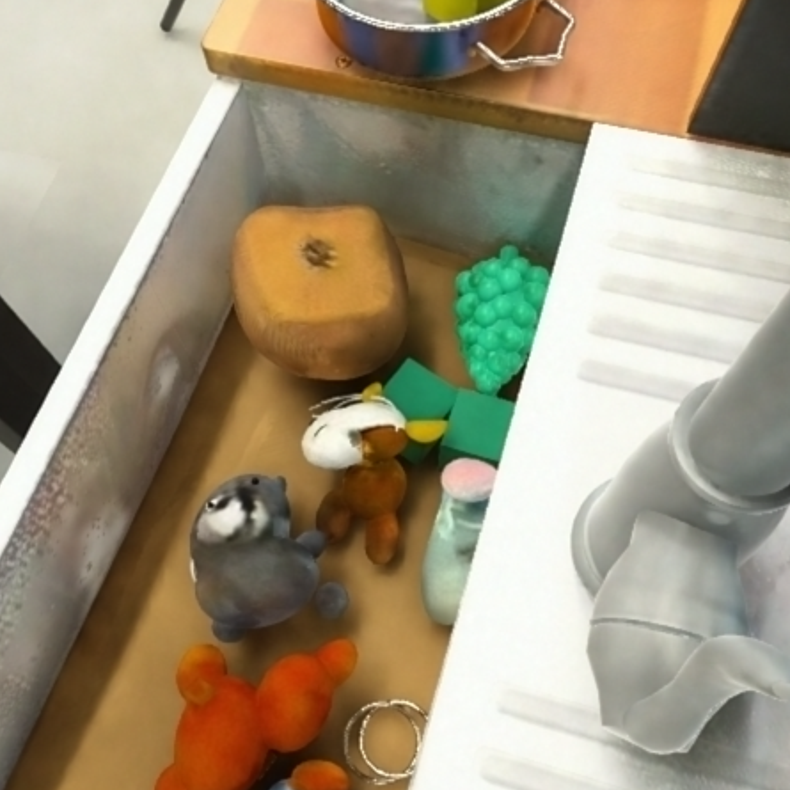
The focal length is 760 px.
How much distance separates the camera from the green bumpy toy at (496, 320) in mm?
Answer: 341 mm
Of the grey faucet lever and the brown round plush toy at (308, 304), which is a longer way from the camera?
Answer: the brown round plush toy
I'm curious how wide the brown round plush toy at (308, 304) is. [mm]
Answer: 74 mm
What is the depth value of the grey plush toy at (231, 593) in mm?
Answer: 272 mm
